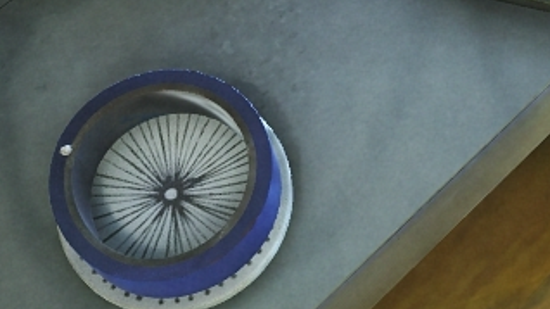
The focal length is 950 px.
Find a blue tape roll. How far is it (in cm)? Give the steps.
Pixel: (201, 94)
Edge pixels: (64, 235), (267, 133)
Size in the image = sqrt((267 - 64)^2 + (235 - 133)^2) = 227 px
Actual size: about 9.2 cm
Depth = focal length * actual size / size in the image = 950 * 9.2 / 227 = 38.5 cm
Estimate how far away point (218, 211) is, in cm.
40.4
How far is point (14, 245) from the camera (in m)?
0.416
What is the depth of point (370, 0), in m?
0.455
